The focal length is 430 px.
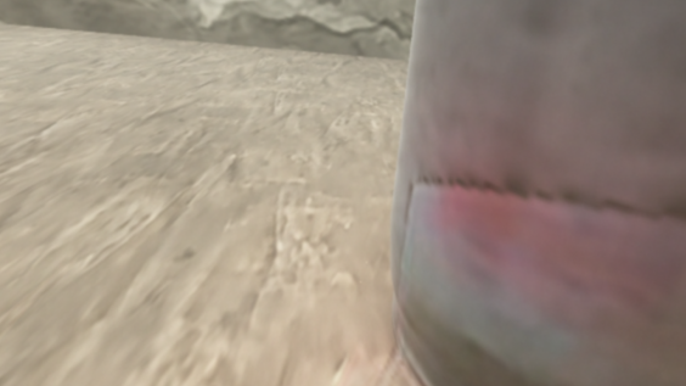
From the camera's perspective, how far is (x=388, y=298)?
0.398 meters

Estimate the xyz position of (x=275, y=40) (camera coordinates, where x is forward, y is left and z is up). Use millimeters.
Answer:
(1513, 221, 520)

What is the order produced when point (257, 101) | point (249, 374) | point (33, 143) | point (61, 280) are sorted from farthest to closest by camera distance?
point (257, 101), point (33, 143), point (61, 280), point (249, 374)

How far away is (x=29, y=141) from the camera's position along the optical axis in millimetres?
688

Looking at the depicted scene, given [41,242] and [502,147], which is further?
[41,242]

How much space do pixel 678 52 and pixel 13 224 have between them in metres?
0.581

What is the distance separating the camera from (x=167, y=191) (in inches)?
22.34

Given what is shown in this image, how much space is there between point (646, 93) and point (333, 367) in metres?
0.267

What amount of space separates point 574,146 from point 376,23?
140.1 centimetres

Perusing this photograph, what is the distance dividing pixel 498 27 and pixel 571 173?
0.069 m

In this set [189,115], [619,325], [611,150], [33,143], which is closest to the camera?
[611,150]

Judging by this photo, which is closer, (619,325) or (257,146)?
(619,325)

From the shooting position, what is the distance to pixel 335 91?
105.6 cm

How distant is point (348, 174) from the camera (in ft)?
2.081

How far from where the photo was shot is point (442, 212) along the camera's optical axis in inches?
9.25

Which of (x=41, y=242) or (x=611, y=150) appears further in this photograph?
(x=41, y=242)

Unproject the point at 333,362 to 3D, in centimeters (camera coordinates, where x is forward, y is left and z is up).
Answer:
(32.7, 0.5, -12.7)

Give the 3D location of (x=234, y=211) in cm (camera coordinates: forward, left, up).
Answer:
(53.1, 12.6, -2.2)

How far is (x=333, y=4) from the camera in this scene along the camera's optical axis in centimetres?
144.1

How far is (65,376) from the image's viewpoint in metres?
0.320

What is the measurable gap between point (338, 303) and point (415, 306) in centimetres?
12.1

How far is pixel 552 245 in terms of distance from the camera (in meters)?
0.185

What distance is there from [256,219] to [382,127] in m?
0.399
